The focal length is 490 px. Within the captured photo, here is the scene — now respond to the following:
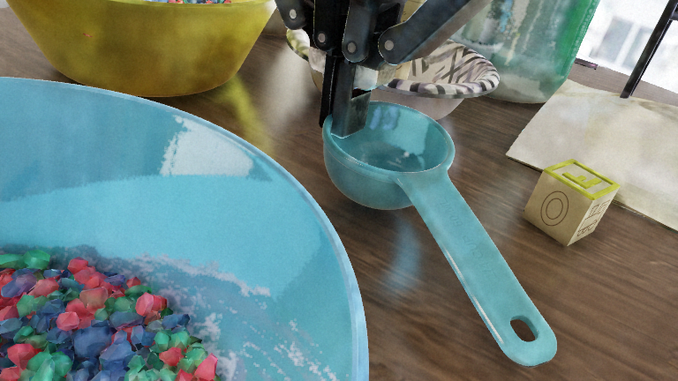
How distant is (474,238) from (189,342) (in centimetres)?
10.9

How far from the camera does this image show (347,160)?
20.9cm

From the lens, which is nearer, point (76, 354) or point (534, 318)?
point (76, 354)

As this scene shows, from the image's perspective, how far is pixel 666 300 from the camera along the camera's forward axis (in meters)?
0.229

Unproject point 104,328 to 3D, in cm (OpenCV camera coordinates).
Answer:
(-6.6, 3.9, 13.9)

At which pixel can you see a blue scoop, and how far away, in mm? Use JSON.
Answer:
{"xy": [410, 143], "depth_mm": 258}

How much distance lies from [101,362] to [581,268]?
0.687ft

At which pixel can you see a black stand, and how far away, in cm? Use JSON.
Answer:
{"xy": [670, 6], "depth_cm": 34.3}

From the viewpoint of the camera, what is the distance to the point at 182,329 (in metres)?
0.146

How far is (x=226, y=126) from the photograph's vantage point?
0.957ft

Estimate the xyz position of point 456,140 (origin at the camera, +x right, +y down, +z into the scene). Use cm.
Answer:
(8.0, -3.4, 33.3)

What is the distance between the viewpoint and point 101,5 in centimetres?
23.8

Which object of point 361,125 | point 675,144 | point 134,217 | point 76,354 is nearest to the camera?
point 76,354

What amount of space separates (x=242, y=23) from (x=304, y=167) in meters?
0.091

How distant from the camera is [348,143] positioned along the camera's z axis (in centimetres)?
25.7

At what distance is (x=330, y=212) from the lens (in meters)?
0.239

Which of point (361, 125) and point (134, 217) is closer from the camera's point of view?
point (134, 217)

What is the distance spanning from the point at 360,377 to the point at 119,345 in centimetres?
7.7

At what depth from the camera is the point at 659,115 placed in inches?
13.66

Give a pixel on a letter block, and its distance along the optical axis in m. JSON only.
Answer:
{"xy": [556, 195], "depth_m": 0.246}
